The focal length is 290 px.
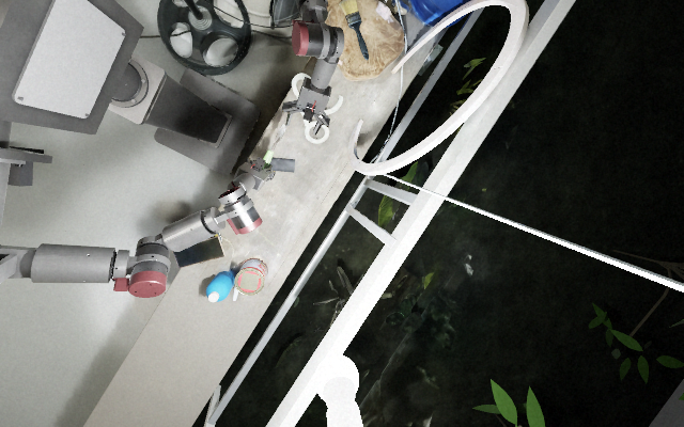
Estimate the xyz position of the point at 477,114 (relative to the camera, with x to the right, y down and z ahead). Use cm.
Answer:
(29.9, -21.9, 65.2)

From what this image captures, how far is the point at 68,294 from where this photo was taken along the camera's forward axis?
1.648m

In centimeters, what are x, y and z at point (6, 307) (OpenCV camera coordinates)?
(-183.5, 51.8, 161.3)

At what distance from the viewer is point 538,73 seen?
6.675 ft

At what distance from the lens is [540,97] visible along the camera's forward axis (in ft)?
6.769

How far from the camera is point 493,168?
82.35 inches

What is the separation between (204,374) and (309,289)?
2.834 ft

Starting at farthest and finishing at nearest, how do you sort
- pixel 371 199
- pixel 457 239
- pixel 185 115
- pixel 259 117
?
pixel 457 239
pixel 371 199
pixel 259 117
pixel 185 115

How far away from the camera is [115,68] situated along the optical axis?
648mm

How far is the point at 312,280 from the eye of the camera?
6.645 feet

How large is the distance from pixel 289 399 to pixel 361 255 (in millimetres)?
1386

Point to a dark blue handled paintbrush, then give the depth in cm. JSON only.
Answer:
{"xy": [348, 13], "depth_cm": 106.1}

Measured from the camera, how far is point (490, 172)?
209.3 cm

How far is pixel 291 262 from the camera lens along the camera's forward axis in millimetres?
1248

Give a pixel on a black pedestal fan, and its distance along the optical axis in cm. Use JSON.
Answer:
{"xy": [200, 18], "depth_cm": 140.6}

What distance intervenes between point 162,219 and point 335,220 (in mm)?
1015

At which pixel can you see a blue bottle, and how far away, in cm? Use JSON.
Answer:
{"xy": [222, 285], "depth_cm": 109.1}

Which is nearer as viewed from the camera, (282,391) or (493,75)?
(493,75)

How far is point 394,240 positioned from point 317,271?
1.428 meters

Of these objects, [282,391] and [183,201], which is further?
[282,391]
